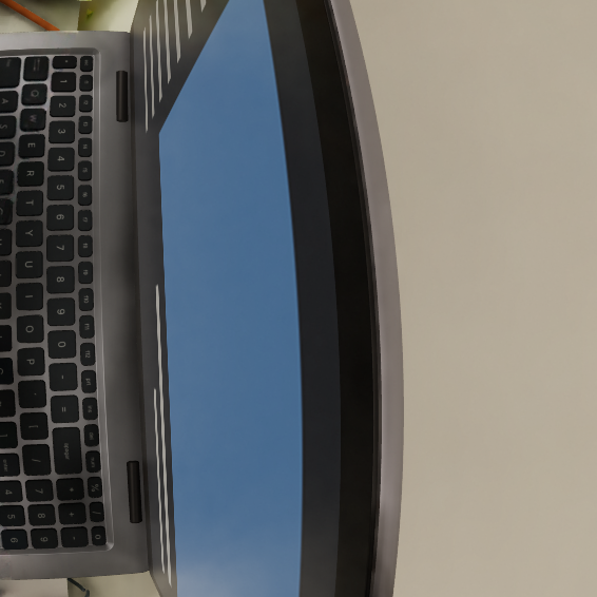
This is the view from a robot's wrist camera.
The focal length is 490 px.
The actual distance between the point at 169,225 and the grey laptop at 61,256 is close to 11 cm.
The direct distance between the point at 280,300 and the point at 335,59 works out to 5 cm.
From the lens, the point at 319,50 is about 8 cm away.
